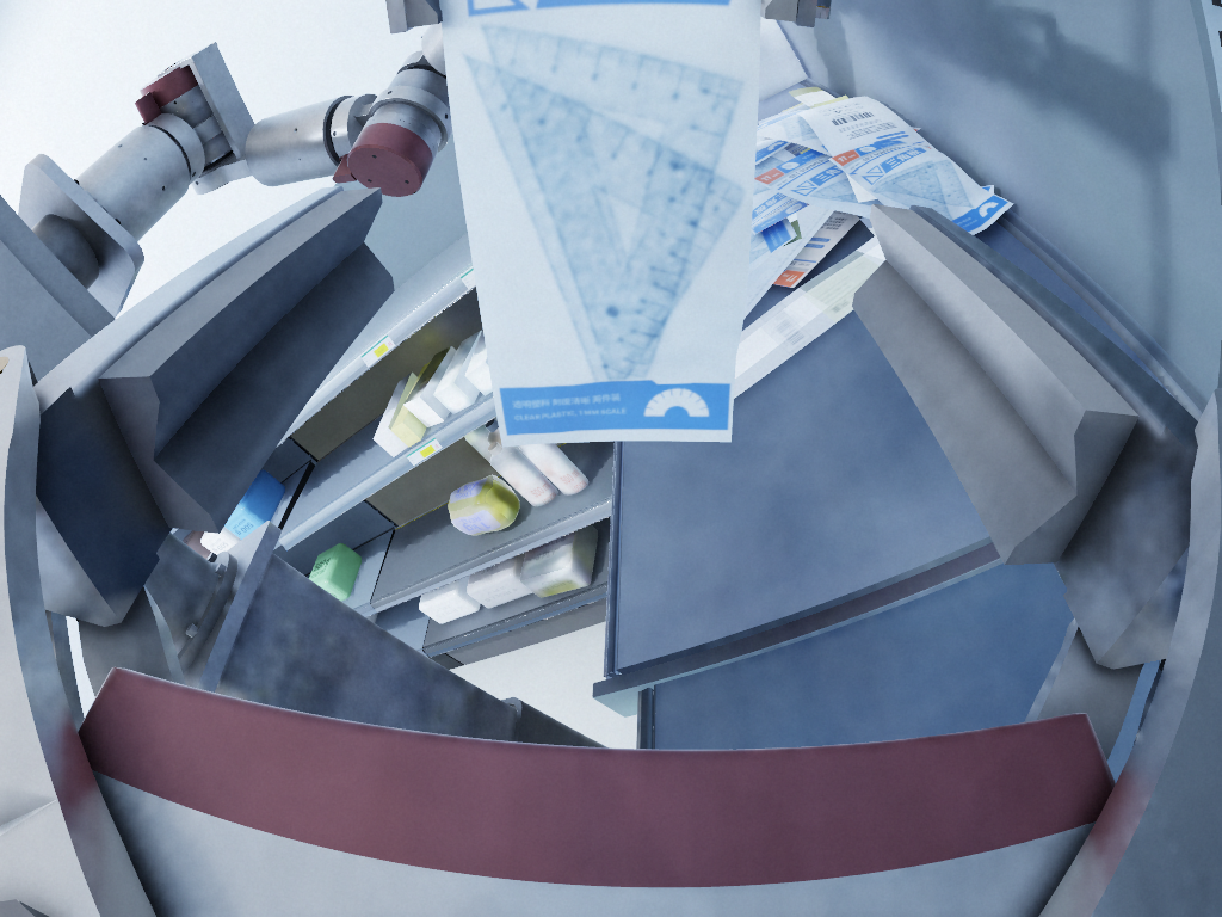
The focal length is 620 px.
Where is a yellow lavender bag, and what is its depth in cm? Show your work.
Pixel: (488, 496)
Edges: (449, 517), (516, 495)
Apparent size = √((516 − 449)² + (517 − 495)²) = 71 px
Physical size ≈ 19.0 cm
Depth = focal length × physical size / apparent size = 620 × 19.0 / 71 = 165.9 cm
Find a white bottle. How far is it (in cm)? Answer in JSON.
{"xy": [544, 453], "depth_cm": 144.6}
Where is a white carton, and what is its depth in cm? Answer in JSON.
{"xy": [386, 439], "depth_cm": 133.9}
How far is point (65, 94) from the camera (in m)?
1.013
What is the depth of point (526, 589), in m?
1.724
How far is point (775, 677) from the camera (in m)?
0.248
